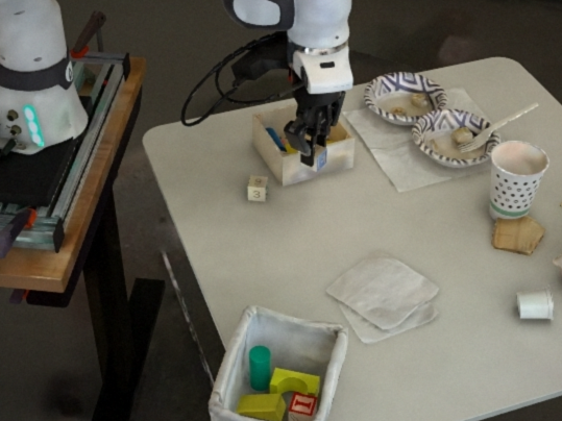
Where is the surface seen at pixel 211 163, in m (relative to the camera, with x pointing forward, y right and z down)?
(1.646, -0.121, -0.082)

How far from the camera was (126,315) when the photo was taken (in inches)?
77.83

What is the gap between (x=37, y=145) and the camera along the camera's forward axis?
1.555 meters

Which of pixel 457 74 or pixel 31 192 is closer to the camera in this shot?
pixel 31 192

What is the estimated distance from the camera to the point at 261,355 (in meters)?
1.236

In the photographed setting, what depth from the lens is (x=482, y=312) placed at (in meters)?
1.388

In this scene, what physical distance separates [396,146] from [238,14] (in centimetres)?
47.2

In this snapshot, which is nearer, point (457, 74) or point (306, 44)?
point (306, 44)

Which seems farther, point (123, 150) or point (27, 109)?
point (123, 150)

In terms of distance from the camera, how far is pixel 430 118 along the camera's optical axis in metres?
1.680

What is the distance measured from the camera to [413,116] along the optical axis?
1.747 meters

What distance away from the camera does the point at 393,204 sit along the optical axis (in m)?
1.565

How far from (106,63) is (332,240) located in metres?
0.593

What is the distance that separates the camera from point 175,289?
2.413 m

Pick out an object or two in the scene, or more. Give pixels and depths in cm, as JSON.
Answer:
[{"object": "white napkin", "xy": [396, 298], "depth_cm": 140.0}, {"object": "light brown chunk", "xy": [512, 238], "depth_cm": 149.1}, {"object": "yellow block", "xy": [288, 382], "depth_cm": 125.5}]

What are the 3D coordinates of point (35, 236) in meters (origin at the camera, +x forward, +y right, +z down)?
(1.444, -0.373, 0.039)

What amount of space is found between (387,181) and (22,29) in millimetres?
637

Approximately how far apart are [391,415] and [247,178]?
0.526 meters
